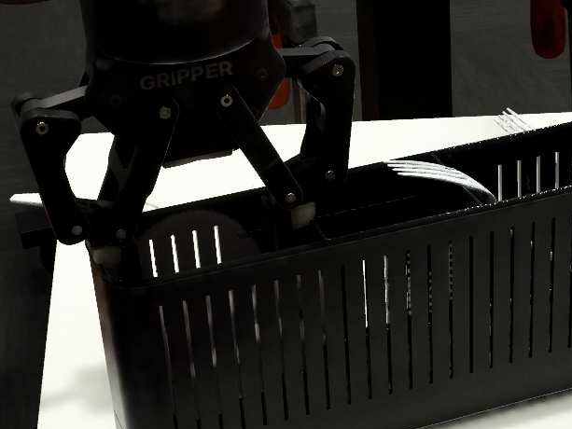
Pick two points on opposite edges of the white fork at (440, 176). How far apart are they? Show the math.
Physical size ≈ 4.7 cm
Opposite edges: (392, 160), (491, 193)
Apparent size = √((491 − 392)² + (193 − 160)²) = 104 px
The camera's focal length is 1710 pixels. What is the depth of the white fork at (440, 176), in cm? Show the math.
Depth = focal length × physical size ÷ apparent size = 1710 × 4.7 ÷ 104 = 77.3 cm
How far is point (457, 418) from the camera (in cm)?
79.7
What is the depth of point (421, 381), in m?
0.779
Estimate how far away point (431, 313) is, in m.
0.763
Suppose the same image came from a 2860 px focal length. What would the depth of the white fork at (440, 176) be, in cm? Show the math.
Depth = focal length × physical size ÷ apparent size = 2860 × 4.7 ÷ 104 = 129.2 cm
